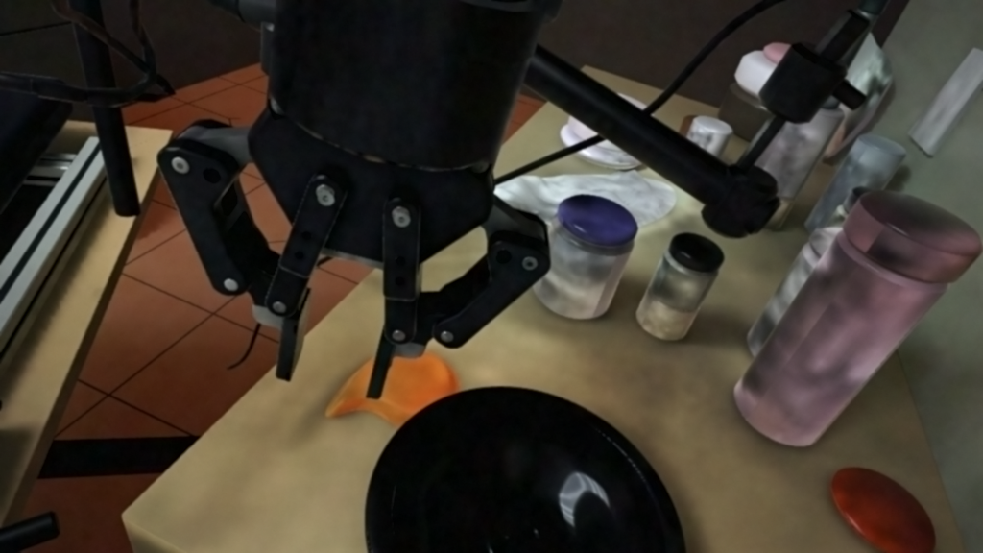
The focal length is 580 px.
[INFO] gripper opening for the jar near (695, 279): 51 millimetres.
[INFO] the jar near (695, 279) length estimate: 105 millimetres.
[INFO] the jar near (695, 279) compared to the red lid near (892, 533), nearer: The red lid.
